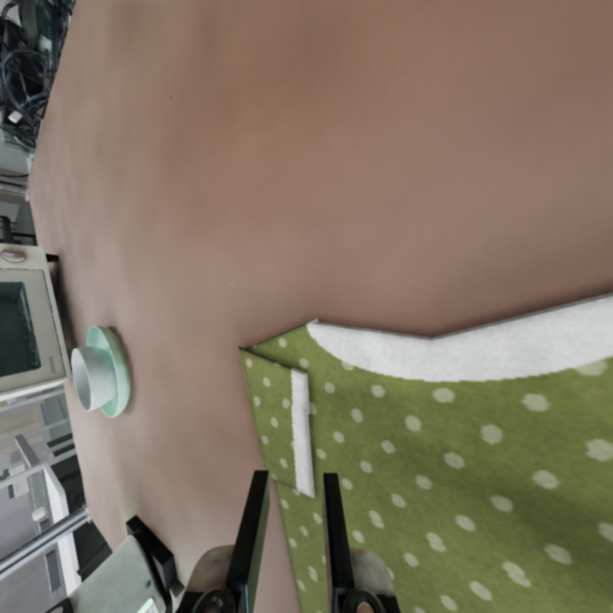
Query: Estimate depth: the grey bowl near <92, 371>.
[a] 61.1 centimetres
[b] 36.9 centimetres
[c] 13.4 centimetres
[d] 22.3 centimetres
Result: b
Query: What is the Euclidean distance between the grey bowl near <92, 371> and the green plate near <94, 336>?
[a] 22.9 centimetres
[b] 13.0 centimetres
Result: b
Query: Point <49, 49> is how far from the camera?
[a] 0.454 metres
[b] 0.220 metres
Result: a
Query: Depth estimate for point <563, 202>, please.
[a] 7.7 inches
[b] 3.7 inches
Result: b
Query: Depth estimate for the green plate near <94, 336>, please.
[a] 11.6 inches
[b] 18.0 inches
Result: b
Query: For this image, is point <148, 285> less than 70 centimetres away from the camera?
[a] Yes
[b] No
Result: a
